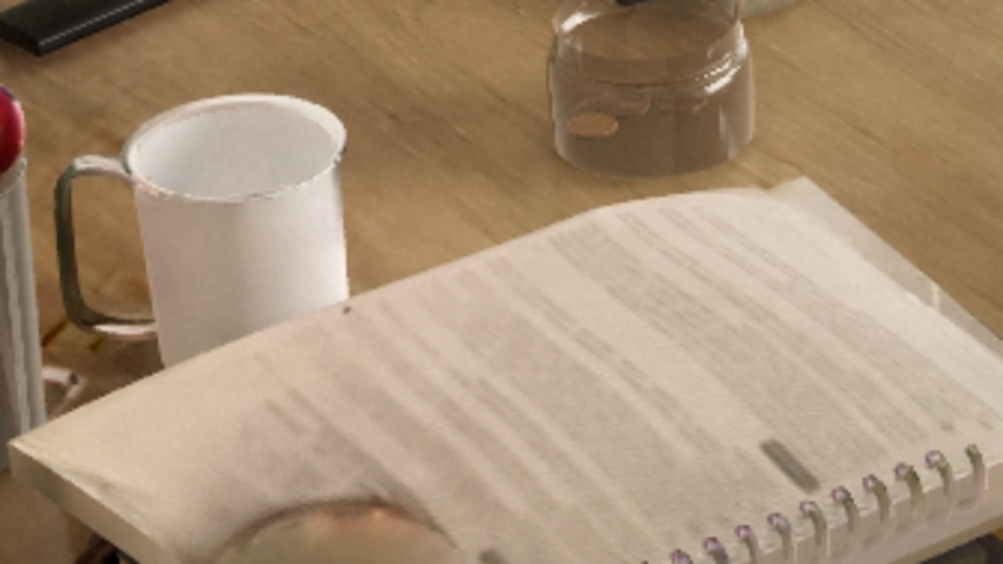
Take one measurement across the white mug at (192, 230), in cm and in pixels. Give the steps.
Actual size ≈ 11.7 cm
Opposite edges: (56, 233), (342, 228)
Size in the image = √((342 − 56)² + (233 − 228)²) = 286 px
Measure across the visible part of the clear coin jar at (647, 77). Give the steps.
Actual size ≈ 8.6 cm
Opposite edges: (546, 77), (752, 77)
Size in the image = 752 − 546 = 206 px
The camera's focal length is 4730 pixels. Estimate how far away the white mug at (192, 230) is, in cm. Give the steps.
Distance from the camera = focal length × actual size ÷ size in the image = 4730 × 11.7 ÷ 286 = 193.5 cm
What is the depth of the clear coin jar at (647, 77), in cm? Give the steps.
Distance from the camera = focal length × actual size ÷ size in the image = 4730 × 8.6 ÷ 206 = 197.5 cm
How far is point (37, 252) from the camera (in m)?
1.949
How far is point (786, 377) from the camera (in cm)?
164.5
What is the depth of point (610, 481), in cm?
159.1
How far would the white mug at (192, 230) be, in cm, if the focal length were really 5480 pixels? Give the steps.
Distance from the camera = focal length × actual size ÷ size in the image = 5480 × 11.7 ÷ 286 = 224.2 cm
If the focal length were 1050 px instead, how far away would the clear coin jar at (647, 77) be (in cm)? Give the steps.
Distance from the camera = focal length × actual size ÷ size in the image = 1050 × 8.6 ÷ 206 = 43.8 cm
